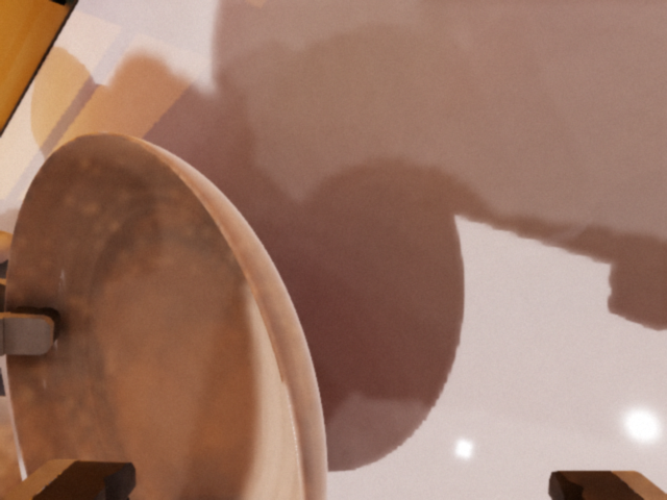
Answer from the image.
Determine whether the spot at (247, 151) or the spot at (545, 442) is closer to the camera.
=> The spot at (545, 442).
distance camera the spot at (566, 181)
=> 15.1 cm.
is the camera less than 40 cm away from the spot at (460, 131)
True or false?
=> True.
Looking at this photo, what's the depth of the spot at (363, 65)?
=> 19.7 cm.
Camera distance of the spot at (17, 33)?
=> 42.8 cm.
